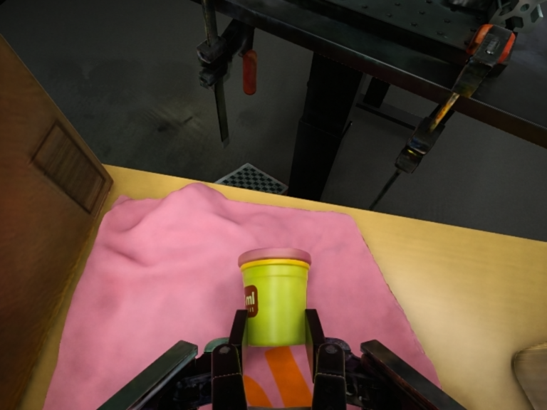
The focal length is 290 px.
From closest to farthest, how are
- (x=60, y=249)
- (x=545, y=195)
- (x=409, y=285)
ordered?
(x=60, y=249)
(x=409, y=285)
(x=545, y=195)

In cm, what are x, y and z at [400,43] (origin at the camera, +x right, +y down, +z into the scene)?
(12.4, -15.8, 28.0)

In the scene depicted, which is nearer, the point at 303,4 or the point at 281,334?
the point at 281,334

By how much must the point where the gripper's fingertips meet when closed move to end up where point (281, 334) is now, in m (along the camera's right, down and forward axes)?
(0.003, 0.000, -0.016)

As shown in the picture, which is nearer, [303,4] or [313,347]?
[313,347]

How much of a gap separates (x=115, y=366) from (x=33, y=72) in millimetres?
1821

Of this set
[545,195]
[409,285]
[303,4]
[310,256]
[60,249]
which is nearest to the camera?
[310,256]

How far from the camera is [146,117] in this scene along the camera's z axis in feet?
4.355

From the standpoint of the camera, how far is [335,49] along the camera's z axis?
0.278 m

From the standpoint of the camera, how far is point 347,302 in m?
0.233

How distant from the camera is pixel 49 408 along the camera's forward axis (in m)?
0.176

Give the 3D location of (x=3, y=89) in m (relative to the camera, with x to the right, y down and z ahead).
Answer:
(-0.152, -0.065, 0.161)

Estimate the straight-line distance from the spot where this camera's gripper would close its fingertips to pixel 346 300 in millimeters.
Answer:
78

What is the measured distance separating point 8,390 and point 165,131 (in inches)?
48.63

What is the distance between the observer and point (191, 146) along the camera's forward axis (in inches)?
49.52

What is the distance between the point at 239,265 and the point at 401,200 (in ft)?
3.681

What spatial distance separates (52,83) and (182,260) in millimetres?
1674

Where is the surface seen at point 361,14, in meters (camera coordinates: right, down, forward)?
(0.085, -0.185, 0.279)

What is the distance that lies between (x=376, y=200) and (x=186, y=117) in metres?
1.170

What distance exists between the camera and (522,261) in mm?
264

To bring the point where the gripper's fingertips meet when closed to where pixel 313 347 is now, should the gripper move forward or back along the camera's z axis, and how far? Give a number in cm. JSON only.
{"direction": "back", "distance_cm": 3.8}

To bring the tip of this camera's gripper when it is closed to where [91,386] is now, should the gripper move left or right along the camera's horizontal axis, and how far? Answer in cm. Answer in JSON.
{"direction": "left", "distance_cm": 11.8}

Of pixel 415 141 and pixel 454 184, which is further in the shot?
pixel 454 184

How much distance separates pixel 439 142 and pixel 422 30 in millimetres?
1246

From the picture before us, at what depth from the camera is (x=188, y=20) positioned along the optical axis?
1.708 metres

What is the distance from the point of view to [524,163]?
1.298 meters

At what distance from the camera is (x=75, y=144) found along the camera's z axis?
0.223 m
